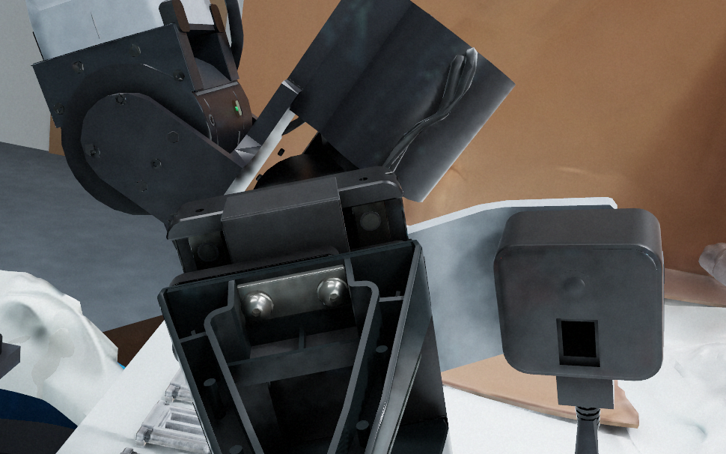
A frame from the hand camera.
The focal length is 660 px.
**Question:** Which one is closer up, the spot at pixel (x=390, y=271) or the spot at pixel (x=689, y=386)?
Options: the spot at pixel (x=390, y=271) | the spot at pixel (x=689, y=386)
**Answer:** the spot at pixel (x=390, y=271)

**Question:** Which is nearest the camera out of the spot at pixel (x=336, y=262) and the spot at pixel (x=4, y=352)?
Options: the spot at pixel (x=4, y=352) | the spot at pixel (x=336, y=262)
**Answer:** the spot at pixel (x=336, y=262)

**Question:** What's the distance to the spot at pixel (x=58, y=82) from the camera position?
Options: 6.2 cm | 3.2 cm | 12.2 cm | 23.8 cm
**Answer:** 23.8 cm

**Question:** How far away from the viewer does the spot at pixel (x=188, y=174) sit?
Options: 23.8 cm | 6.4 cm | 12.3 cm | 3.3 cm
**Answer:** 23.8 cm

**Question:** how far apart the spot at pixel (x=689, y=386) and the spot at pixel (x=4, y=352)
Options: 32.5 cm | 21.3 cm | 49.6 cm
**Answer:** 49.6 cm

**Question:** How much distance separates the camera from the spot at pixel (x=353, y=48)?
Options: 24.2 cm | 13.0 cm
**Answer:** 24.2 cm

